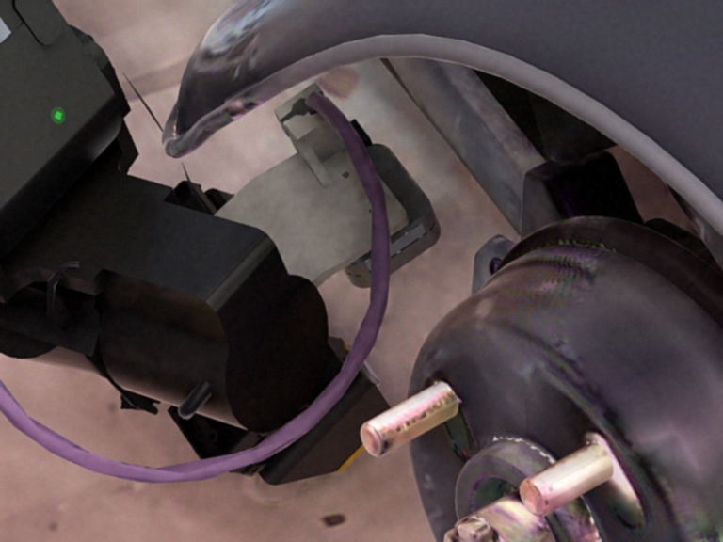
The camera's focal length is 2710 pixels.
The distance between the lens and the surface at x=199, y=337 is 923mm.
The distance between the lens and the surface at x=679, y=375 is 763mm.
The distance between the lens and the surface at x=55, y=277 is 936mm.
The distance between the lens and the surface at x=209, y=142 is 1239mm.
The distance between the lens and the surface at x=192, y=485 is 1126mm.
